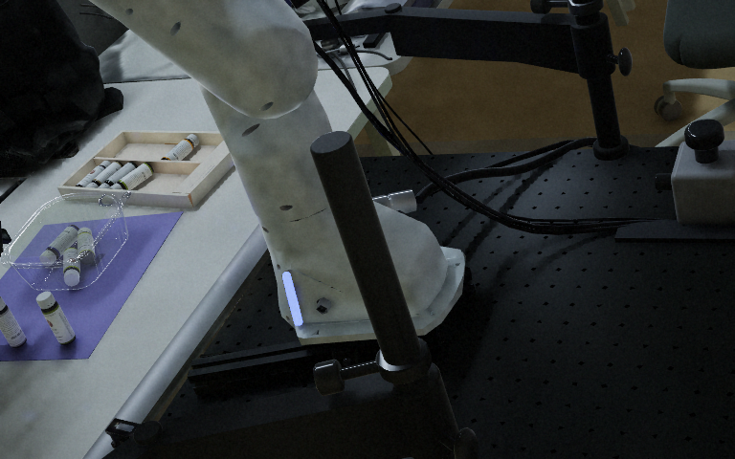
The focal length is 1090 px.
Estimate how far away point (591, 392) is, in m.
1.075
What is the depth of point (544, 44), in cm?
135.3
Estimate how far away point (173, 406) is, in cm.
123.9
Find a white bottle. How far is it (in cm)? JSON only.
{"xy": [137, 173], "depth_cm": 177.2}
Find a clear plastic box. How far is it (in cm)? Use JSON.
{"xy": [55, 234], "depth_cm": 157.7}
